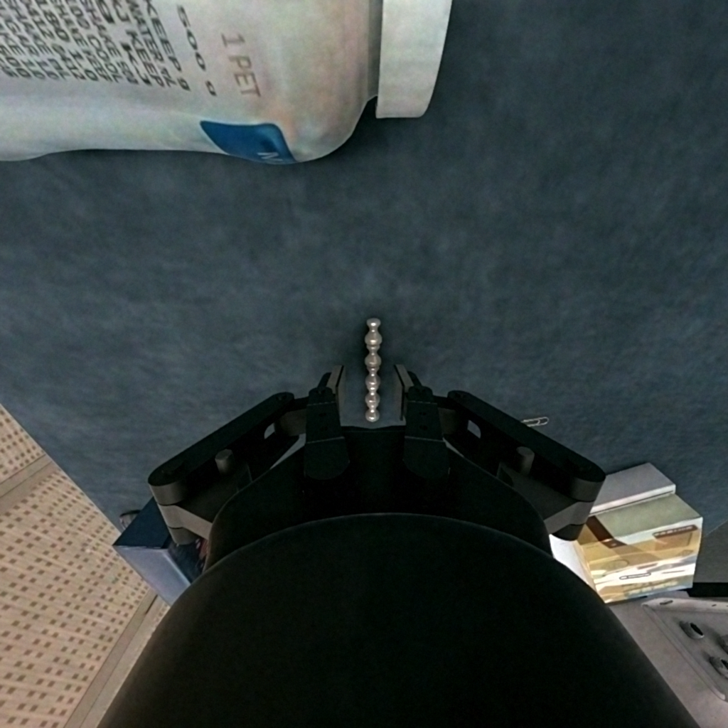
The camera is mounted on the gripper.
Q: Which one's further back, the yellow box at (606, 535) or the point at (57, 178)?
A: The yellow box at (606, 535).
Q: How far apart are the point at (57, 178) and the yellow box at (606, 535) in real space, point to point?
A: ~45.1cm.
Q: From this vantage point, how far off is the point at (92, 662)?
A: ~55.9cm.
Q: Which is more close to camera, the point at (629, 282) or the point at (104, 386)?
A: The point at (629, 282).
Q: Can you tell how far the point at (298, 387) is from the camera?
A: ~17.4cm.
Q: Can you tell how far the point at (662, 175) is from the camera?
A: ~11.3cm.
Q: What's the depth of the point at (488, 121) in this frame?
A: ~10.4cm.
